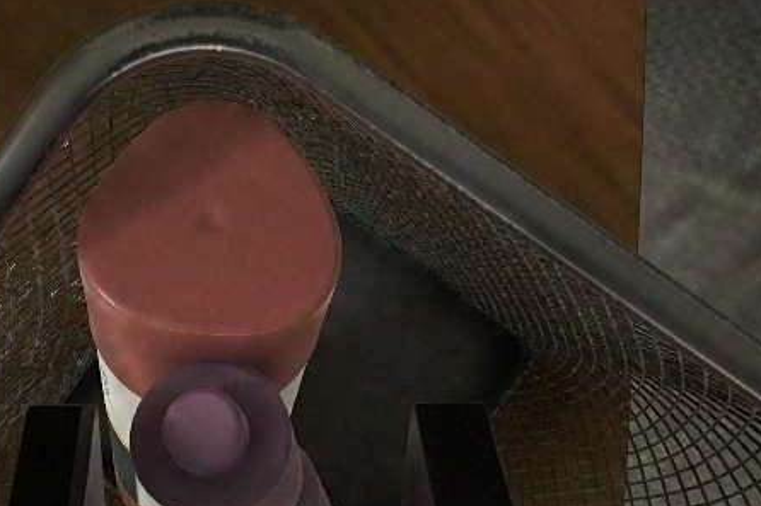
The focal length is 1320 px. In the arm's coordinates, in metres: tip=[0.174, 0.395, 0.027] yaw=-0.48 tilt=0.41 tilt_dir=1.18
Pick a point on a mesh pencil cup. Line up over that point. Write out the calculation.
Mesh pencil cup: at (352, 391)
Spot straight below the gripper: (257, 434)
Error right in the image ≈ 0.016 m
Error up in the image ≈ -0.013 m (measured in the arm's xy plane; from this camera angle, the point appears above the landing spot)
Image right, in the arm's axes = (cos(yaw), sin(yaw)) = (cos(-0.48), sin(-0.48)) = (0.887, -0.462)
Image up, in the arm's axes = (-sin(yaw), cos(yaw)) = (0.462, 0.887)
Move = error right · image right + error up · image up = 0.016 · (0.887, -0.462) + (-0.013) · (0.462, 0.887) = (0.008, -0.019) m
New position = tip + move = (0.174, 0.395) + (0.008, -0.019) = (0.182, 0.376) m
Distance to move = √(0.008² + (-0.019)²) = 0.021 m
Lined up before moving (within 0.02 m)? 0.021 ≥ 0.02, so no
